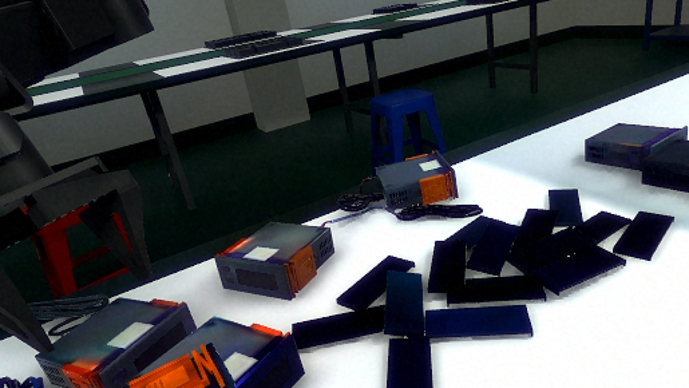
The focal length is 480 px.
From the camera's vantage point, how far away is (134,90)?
2.031 m

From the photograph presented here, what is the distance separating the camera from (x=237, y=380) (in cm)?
28.9

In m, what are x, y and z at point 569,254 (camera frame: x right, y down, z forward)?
(0.182, 0.049, 0.379)

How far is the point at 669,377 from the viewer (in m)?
0.265

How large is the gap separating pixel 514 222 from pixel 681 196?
0.539ft

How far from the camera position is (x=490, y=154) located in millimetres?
636

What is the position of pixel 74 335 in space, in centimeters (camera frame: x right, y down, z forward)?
(-20.1, 10.6, 37.3)

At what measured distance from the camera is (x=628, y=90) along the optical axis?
31.51 inches

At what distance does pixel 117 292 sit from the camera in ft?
1.578

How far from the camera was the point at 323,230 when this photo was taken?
1.497ft

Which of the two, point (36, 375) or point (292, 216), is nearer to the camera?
point (36, 375)

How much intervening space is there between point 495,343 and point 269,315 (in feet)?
0.594

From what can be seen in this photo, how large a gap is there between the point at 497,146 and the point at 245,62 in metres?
1.749

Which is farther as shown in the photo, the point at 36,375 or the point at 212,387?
the point at 36,375

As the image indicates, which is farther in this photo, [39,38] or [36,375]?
[39,38]

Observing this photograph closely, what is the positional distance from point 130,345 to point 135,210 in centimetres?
10.3

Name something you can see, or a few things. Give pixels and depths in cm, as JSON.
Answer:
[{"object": "black slab", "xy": [590, 266], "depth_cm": 36.1}, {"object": "gray controller", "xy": [254, 258], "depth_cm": 42.3}]

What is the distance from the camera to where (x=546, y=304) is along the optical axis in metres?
0.343
